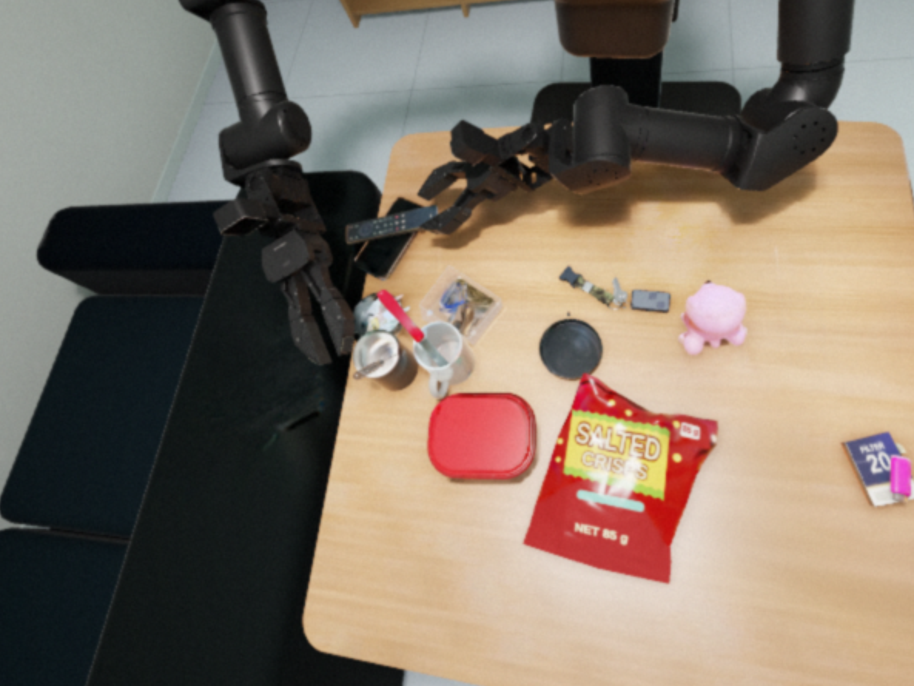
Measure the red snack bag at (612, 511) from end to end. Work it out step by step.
Physical size ~ 22.4 cm
Edge pixels: (594, 567), (647, 410)
Size in pixels = sqrt((647 - 594)**2 + (567 - 410)**2) = 166 px
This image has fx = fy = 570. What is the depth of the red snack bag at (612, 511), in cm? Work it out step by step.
Depth = focal length * physical size / size in pixels = 570 * 22.4 / 166 = 76.9 cm
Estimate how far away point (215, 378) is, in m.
1.08
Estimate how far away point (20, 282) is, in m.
1.77
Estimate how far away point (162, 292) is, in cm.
155.4
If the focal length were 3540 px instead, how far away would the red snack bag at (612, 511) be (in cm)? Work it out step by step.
Depth = focal length * physical size / size in pixels = 3540 * 22.4 / 166 = 477.7 cm
